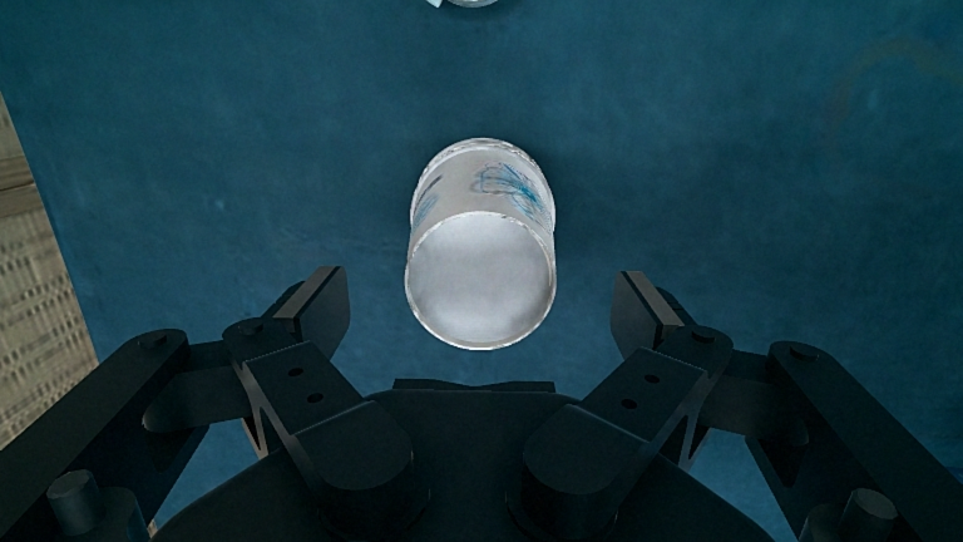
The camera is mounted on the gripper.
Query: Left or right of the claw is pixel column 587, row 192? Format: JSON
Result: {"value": "right"}
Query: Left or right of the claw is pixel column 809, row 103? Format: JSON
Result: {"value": "right"}
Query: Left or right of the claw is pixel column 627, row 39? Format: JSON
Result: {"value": "right"}
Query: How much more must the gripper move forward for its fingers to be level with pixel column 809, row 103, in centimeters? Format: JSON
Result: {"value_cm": 10.7}
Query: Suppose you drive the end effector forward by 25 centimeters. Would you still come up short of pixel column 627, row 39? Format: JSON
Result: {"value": false}
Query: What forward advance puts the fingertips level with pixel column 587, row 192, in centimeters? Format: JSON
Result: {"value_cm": 10.6}
